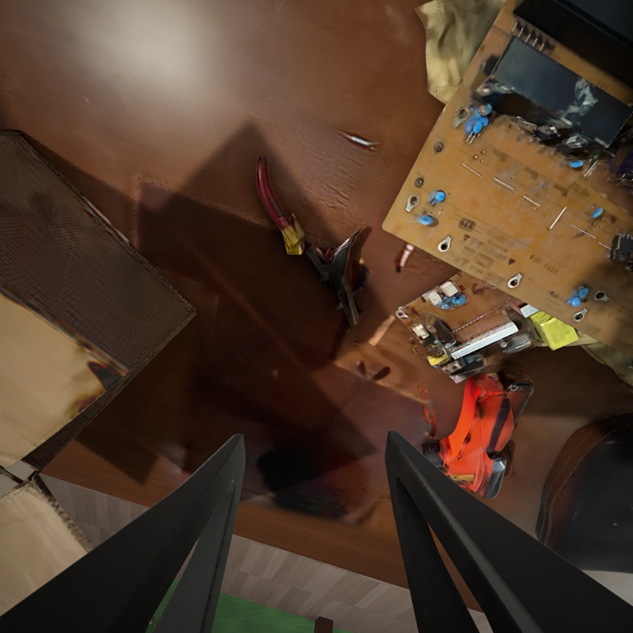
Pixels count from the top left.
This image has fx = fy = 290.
Question: 3 inches: is pixel [34, 322] farther than that from the camera? Return a boolean.
Answer: True

Question: Give the depth of pixel [484, 344] relative to the camera.
Answer: About 10.1 inches.

Question: What is the depth value of pixel [588, 186]?
Answer: About 7.7 inches.

